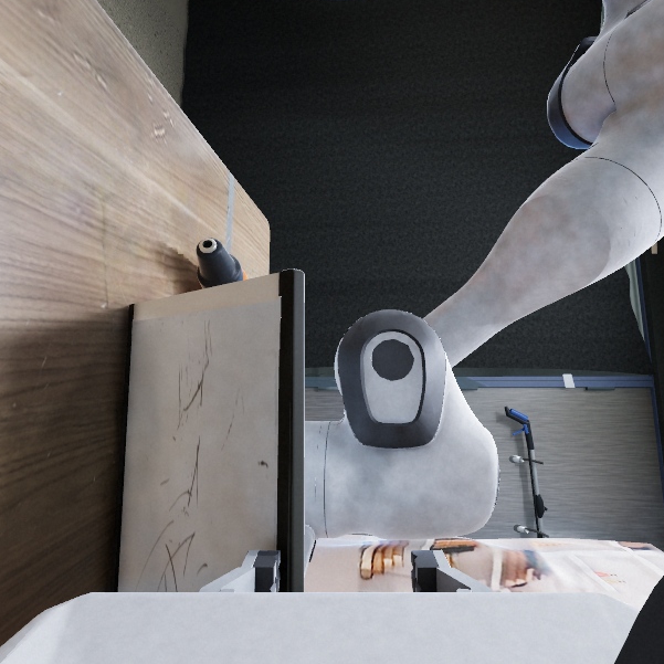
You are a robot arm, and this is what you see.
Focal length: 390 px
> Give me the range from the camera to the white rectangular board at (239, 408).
The distance between the camera and the white rectangular board at (239, 408) comes out to 22.6 cm.
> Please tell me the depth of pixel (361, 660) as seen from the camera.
Seen from the camera, pixel (361, 660) lies at a depth of 11.7 cm.
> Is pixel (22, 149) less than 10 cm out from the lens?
no
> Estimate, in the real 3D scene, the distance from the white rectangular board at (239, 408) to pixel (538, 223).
The real-world distance between the white rectangular board at (239, 408) and pixel (538, 223) is approximately 30.0 cm.
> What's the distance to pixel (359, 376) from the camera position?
Pixel (359, 376) appears at a camera distance of 29.8 cm.
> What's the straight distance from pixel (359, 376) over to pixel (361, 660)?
As the crow flies, pixel (359, 376) to pixel (361, 660) is 19.1 cm.
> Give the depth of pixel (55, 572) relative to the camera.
From where the picture was taken, pixel (55, 572) is about 27.9 cm away.
